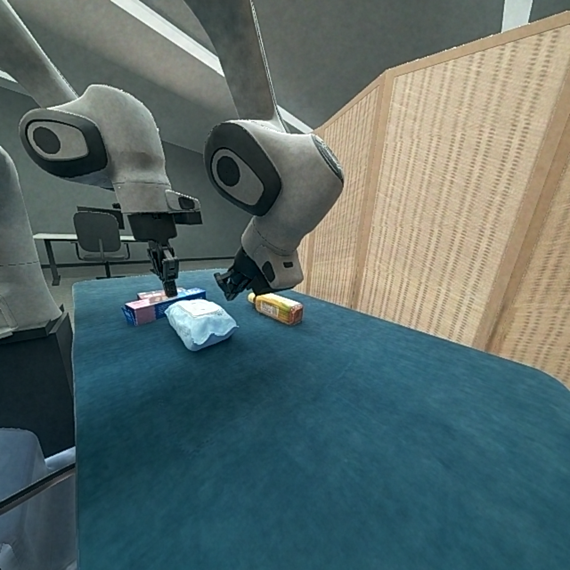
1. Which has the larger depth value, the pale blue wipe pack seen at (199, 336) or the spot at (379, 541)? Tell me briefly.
Farther: the pale blue wipe pack seen at (199, 336)
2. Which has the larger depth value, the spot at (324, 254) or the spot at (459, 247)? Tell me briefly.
Farther: the spot at (324, 254)
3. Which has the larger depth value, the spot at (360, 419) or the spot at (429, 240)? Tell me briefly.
Farther: the spot at (429, 240)
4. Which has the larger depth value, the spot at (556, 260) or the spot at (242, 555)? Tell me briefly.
Farther: the spot at (556, 260)
